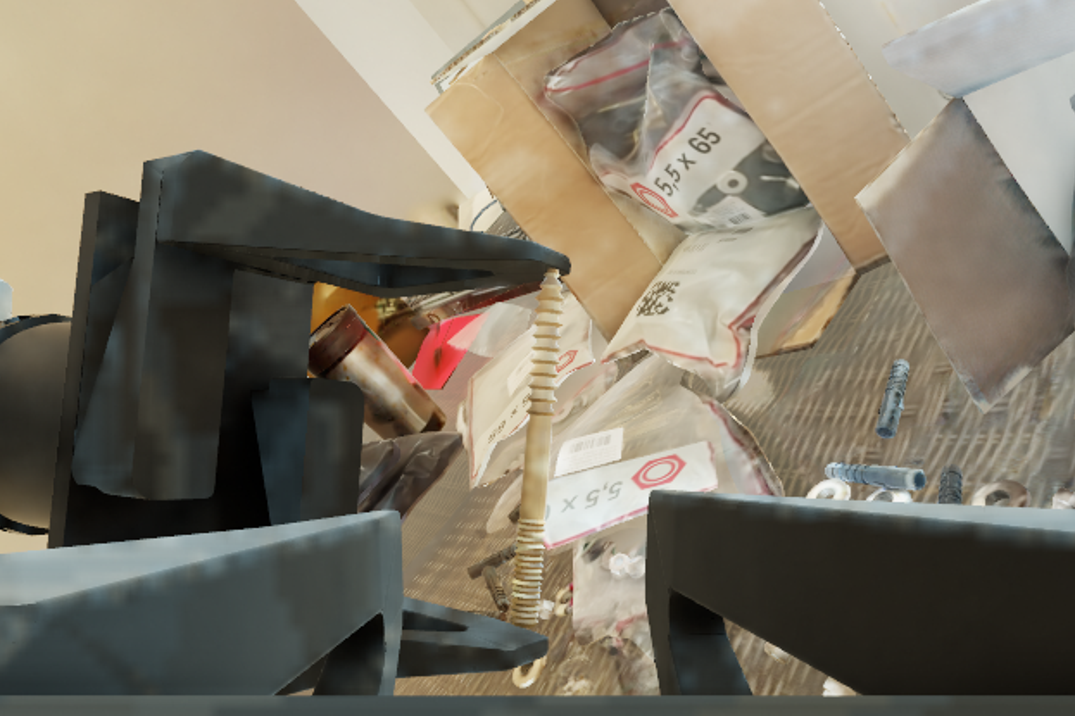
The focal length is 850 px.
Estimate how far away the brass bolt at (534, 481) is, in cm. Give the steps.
Real span ≈ 6.6 cm
Edge pixels: (523, 627), (552, 269)
Span in the image = √((552 − 523)² + (627 − 269)²) = 359 px
Depth = focal length × real span / span in the image = 850 × 6.6 / 359 = 15.6 cm
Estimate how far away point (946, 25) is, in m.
0.304
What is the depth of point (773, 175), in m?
0.585
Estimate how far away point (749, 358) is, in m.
0.562
